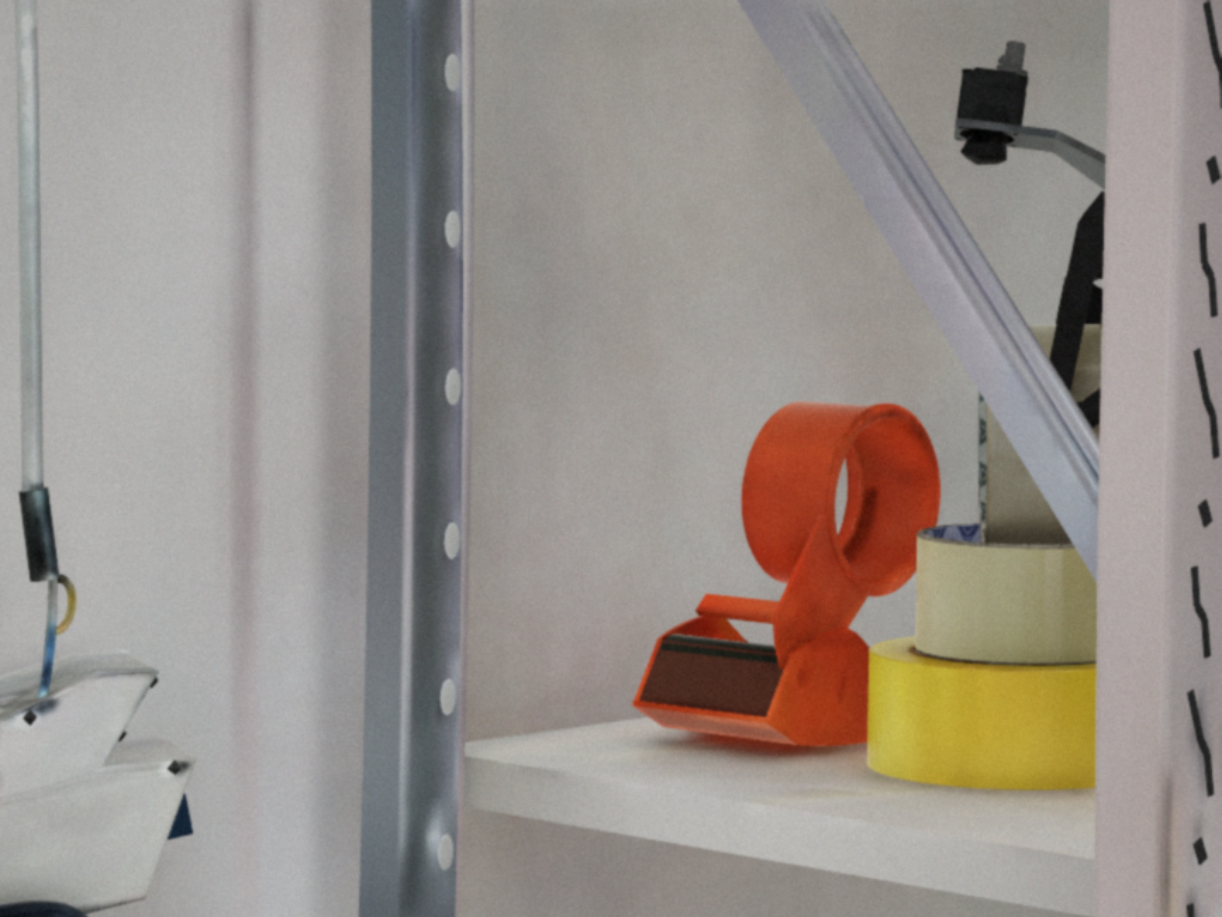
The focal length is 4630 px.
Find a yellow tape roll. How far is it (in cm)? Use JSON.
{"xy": [981, 747], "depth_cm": 172.8}
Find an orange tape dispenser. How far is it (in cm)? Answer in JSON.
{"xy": [807, 689], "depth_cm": 180.7}
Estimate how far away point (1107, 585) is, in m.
1.498
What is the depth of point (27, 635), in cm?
170.5
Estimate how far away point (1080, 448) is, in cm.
153.9
